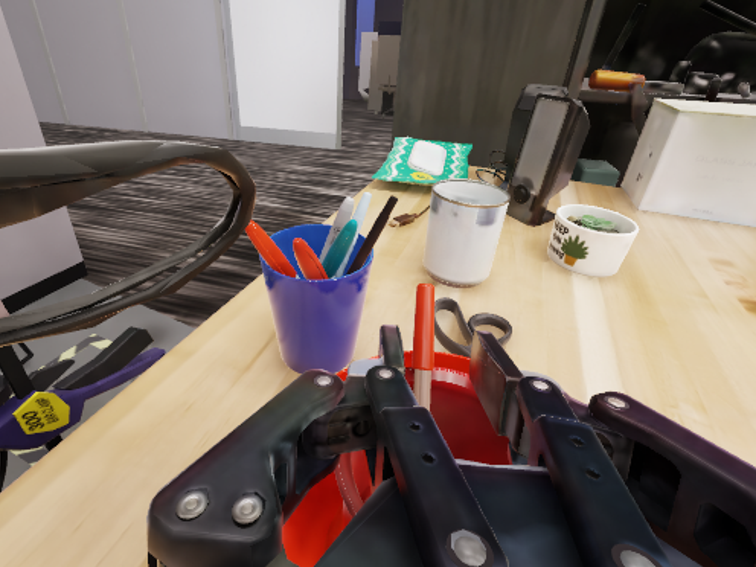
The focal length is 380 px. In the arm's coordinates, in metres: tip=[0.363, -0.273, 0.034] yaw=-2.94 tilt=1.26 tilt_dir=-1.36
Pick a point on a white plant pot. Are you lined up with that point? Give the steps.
White plant pot: at (573, 243)
Where the gripper would land, going straight down: (421, 407)
Error right in the image ≈ 0.197 m
Error up in the image ≈ 0.263 m
Image right, in the arm's axes = (cos(yaw), sin(yaw)) = (cos(-2.94), sin(-2.94)) = (-0.980, -0.200)
Image up, in the arm's axes = (-sin(yaw), cos(yaw)) = (0.200, -0.980)
Move = error right × image right + error up × image up = 0.197 × (-0.980, -0.200) + 0.263 × (0.200, -0.980) = (-0.140, -0.297) m
Target = tip + move = (0.363, -0.273) + (-0.140, -0.297) = (0.223, -0.570) m
Distance to move = √((-0.140)² + (-0.297)²) = 0.328 m
Lined up (within 0.02 m)? 0.328 ≥ 0.02, so no
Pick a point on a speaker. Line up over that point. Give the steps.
Speaker: at (549, 133)
Where the gripper would land, going straight down: (421, 407)
Error right in the image ≈ 0.199 m
Error up in the image ≈ 0.399 m
Image right, in the arm's axes = (cos(yaw), sin(yaw)) = (cos(-2.94), sin(-2.94)) = (-0.980, -0.200)
Image up, in the arm's axes = (-sin(yaw), cos(yaw)) = (0.200, -0.980)
Move = error right × image right + error up × image up = 0.199 × (-0.980, -0.200) + 0.399 × (0.200, -0.980) = (-0.115, -0.431) m
Target = tip + move = (0.363, -0.273) + (-0.115, -0.431) = (0.248, -0.704) m
Distance to move = √((-0.115)² + (-0.431)²) = 0.446 m
Lined up already (within 0.02 m)? 0.446 ≥ 0.02, so no
